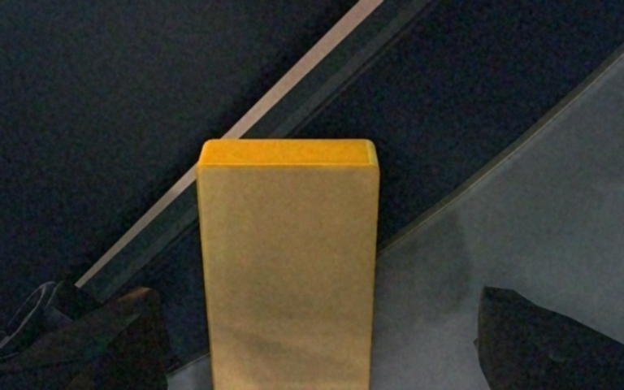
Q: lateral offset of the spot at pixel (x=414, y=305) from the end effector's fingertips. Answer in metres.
right: 0.017m
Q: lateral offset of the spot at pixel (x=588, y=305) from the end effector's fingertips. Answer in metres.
right: 0.051m
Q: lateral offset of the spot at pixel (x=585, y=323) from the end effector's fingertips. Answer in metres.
right: 0.051m
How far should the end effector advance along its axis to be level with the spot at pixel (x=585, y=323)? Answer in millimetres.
8mm
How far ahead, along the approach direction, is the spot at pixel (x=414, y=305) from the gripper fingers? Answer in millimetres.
7mm
